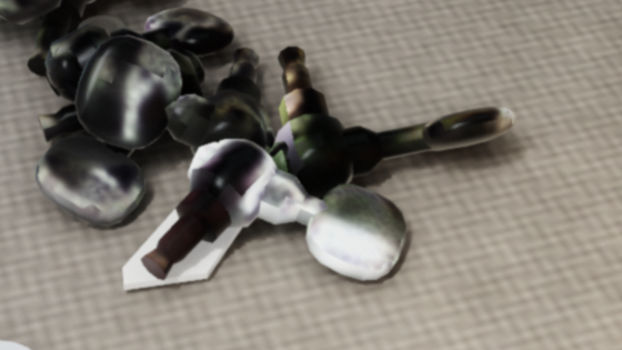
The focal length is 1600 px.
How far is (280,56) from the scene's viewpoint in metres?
0.33

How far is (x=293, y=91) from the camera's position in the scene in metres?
0.32

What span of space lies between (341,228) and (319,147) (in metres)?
0.02

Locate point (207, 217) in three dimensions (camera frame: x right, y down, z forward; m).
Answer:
(-0.019, 0.008, 0.292)

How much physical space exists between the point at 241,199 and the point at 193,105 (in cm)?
2.5

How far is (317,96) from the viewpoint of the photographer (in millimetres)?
320

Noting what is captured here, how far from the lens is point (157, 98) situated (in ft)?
1.01

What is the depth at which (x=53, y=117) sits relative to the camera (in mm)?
319

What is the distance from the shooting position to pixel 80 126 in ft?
1.05

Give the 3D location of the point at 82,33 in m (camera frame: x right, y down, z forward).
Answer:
(-0.046, -0.029, 0.325)

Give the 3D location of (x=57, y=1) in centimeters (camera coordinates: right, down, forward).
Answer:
(-5.3, -3.6, 33.7)

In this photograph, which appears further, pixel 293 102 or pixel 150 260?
pixel 293 102

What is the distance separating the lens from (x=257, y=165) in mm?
296

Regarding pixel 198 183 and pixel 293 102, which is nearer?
pixel 198 183

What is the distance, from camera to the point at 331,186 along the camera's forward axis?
30.9cm

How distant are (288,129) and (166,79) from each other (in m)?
0.03

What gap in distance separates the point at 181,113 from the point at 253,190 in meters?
0.02

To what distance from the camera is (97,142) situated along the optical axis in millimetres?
312

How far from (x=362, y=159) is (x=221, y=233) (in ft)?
0.11
